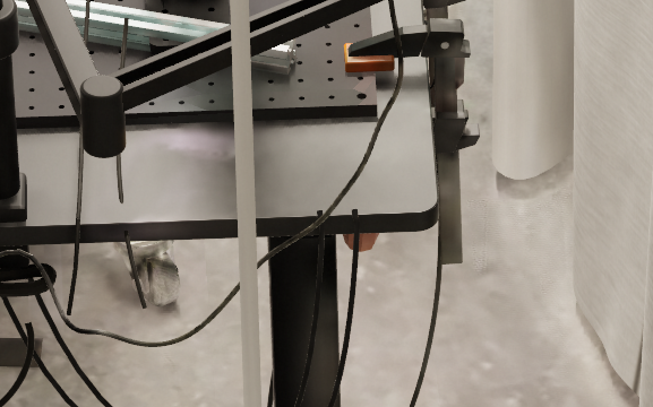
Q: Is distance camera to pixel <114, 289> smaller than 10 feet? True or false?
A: false
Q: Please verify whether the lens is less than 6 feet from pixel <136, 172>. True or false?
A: false
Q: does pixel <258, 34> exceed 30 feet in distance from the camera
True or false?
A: false
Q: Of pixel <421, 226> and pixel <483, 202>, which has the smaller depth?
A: pixel <421, 226>
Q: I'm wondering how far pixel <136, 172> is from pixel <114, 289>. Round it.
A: roughly 5 feet
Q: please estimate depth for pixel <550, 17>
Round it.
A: roughly 20 feet
